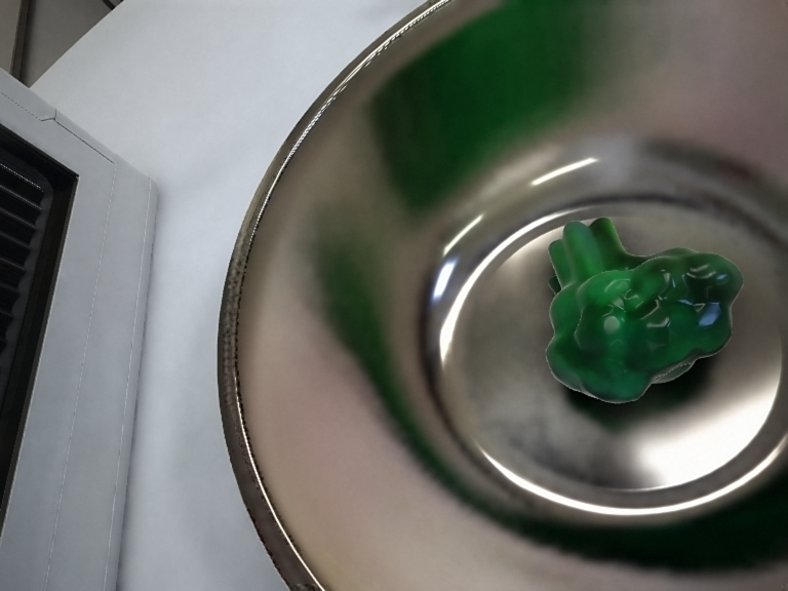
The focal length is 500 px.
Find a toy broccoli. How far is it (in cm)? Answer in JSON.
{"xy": [652, 305], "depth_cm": 12.2}
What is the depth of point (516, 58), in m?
0.16
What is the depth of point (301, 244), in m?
0.15
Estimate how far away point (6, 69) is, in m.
1.00
